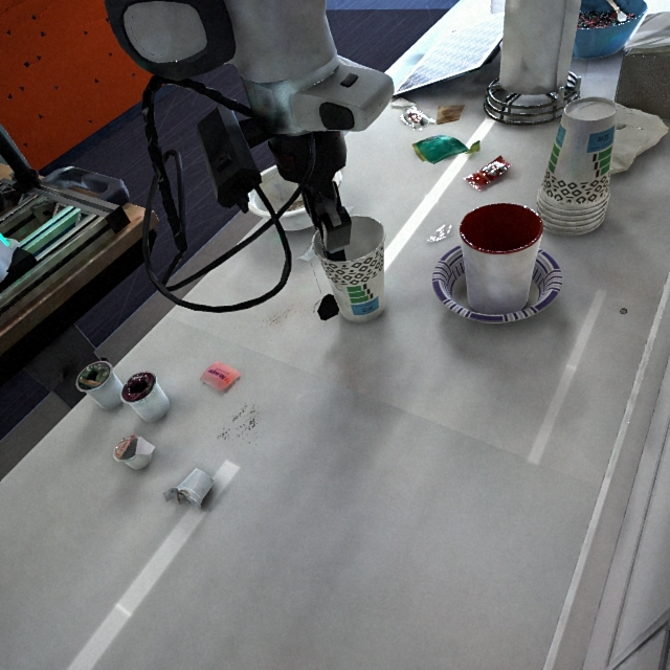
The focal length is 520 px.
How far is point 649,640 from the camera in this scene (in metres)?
0.17

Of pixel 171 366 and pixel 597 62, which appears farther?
pixel 597 62

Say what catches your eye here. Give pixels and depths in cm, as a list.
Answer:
- coffee pod (101, 381): 63.2 cm
- flat rectangular board (475, 47): 103.5 cm

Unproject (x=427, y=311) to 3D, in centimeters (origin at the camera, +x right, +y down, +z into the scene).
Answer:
(11.9, -3.0, 66.7)

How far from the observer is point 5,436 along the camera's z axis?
1.83 meters

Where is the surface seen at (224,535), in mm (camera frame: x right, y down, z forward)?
(-110, 200, 521)

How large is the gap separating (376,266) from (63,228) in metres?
0.66

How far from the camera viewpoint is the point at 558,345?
0.59m

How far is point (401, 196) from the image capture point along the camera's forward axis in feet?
2.77

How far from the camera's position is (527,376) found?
1.887 ft

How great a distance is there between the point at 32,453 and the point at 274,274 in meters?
0.39

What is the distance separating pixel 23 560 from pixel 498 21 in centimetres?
124.6

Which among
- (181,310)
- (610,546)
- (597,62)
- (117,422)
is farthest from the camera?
(597,62)

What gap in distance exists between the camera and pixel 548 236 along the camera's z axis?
0.72m

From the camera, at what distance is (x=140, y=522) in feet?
1.80

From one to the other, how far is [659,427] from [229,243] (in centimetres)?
216.0

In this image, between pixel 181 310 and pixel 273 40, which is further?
pixel 181 310

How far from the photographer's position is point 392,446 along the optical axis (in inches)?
21.66
